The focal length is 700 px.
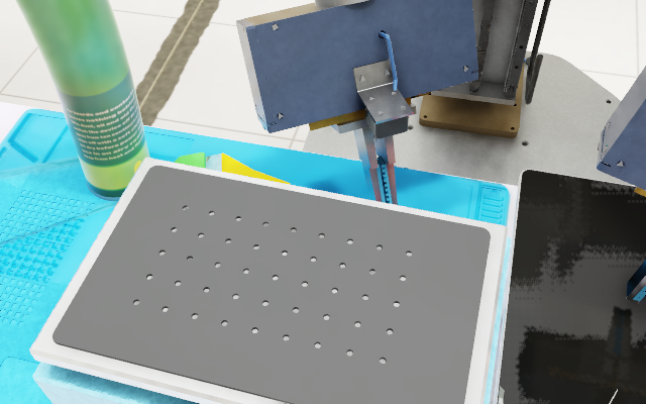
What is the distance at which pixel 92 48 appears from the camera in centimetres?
48.4

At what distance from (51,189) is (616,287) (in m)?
0.470

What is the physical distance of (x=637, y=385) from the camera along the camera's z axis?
472mm

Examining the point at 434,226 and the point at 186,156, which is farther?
the point at 186,156

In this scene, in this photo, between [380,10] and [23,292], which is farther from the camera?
[23,292]

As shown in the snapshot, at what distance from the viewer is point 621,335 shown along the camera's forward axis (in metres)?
0.496

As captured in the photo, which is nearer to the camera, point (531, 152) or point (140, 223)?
point (140, 223)

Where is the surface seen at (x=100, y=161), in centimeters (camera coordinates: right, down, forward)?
(-17.9, -3.3, 56.2)

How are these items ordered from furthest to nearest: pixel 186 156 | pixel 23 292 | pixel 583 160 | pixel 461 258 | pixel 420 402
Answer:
1. pixel 583 160
2. pixel 186 156
3. pixel 23 292
4. pixel 461 258
5. pixel 420 402

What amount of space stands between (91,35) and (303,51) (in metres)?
0.146

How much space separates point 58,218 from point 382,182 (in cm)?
27.6

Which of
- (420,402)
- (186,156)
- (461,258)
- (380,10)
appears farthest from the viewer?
(186,156)

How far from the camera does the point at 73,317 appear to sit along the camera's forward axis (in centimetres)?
39.5

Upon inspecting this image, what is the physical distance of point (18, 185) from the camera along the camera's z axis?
0.616m

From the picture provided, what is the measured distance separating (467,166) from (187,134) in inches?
24.42

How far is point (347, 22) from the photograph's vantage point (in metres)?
0.469

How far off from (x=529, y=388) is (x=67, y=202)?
40.2 cm

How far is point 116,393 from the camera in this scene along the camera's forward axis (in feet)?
1.291

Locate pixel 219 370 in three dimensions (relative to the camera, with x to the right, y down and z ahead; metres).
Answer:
(-0.055, 0.089, 0.371)

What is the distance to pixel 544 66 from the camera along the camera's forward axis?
130.4 centimetres

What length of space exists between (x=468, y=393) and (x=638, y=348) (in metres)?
0.194

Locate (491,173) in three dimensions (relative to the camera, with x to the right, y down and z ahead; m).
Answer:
(0.274, -0.047, 1.139)

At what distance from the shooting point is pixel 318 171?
61.4cm
